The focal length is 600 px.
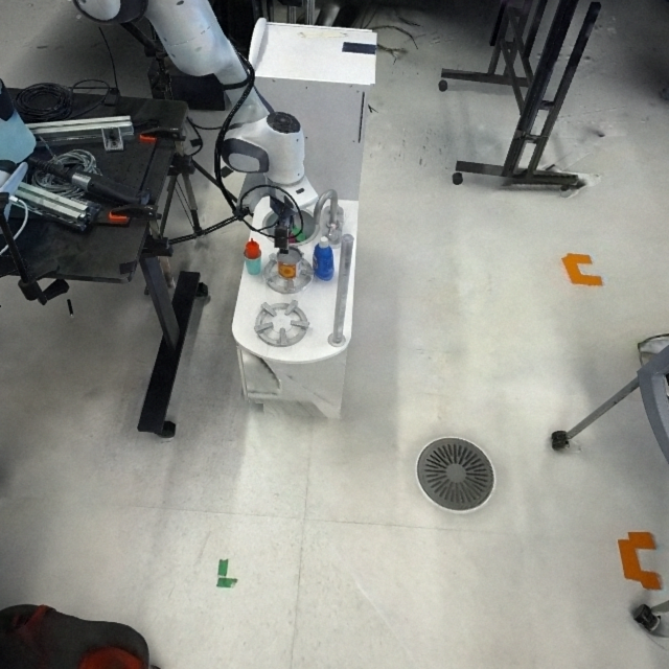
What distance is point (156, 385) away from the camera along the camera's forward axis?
5.980ft

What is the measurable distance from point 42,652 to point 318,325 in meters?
0.976

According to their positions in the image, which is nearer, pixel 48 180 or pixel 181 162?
pixel 48 180

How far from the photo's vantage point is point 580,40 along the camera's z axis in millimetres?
2008

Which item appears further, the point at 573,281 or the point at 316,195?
the point at 573,281

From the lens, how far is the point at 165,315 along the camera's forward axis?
1748 mm

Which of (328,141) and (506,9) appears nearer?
(328,141)

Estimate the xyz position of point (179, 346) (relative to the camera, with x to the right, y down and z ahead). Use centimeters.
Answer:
(-49.0, 3.8, 190.7)

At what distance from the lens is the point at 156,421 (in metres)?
1.752

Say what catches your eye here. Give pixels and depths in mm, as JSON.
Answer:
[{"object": "blue bottle", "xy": [322, 258], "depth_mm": 1559}, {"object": "toy faucet", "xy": [330, 192], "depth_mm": 1589}]

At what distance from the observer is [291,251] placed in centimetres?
158.3

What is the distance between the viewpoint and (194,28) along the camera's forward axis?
1066 millimetres

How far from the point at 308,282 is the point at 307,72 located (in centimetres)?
52.8

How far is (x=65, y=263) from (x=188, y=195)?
0.443 metres

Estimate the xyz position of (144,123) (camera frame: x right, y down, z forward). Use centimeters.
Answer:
(-46.3, -51.4, 147.5)

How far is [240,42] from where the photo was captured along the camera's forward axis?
2910mm

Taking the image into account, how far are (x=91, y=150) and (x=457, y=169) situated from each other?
1.549 m

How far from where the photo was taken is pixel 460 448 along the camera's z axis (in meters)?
1.845
